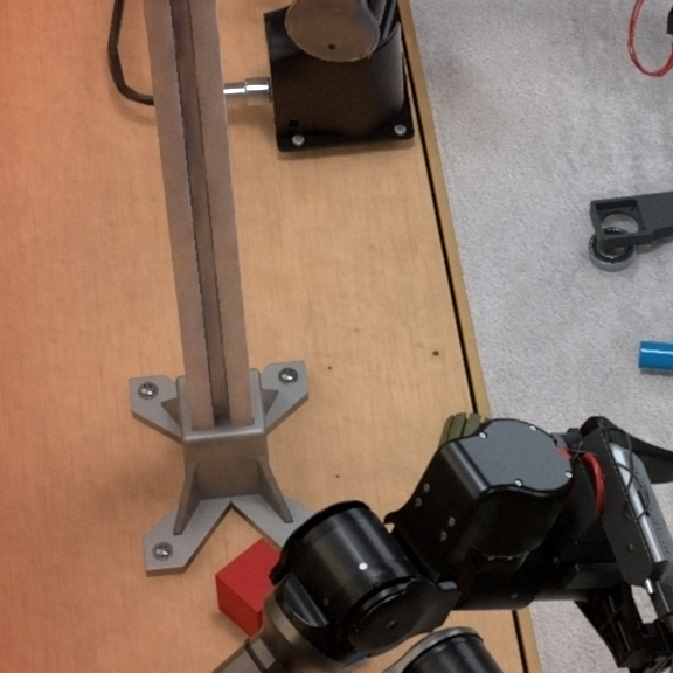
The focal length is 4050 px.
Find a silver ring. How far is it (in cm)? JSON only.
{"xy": [618, 262], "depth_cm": 271.4}
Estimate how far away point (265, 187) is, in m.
2.766
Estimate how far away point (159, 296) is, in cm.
270.9
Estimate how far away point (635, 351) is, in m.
2.682
